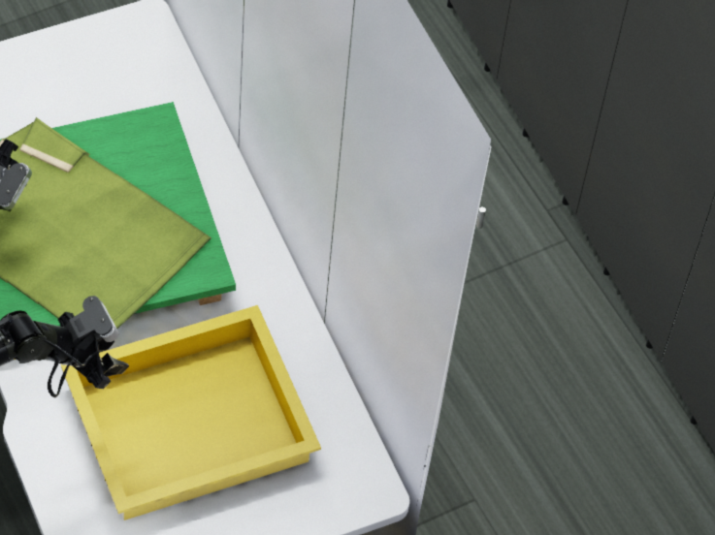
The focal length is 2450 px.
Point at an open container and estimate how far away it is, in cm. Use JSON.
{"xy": [192, 380], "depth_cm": 425.4}
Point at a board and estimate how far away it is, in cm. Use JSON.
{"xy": [156, 164], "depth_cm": 441.3}
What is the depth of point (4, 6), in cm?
565.0
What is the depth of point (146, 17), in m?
4.69
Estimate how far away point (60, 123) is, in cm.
454.9
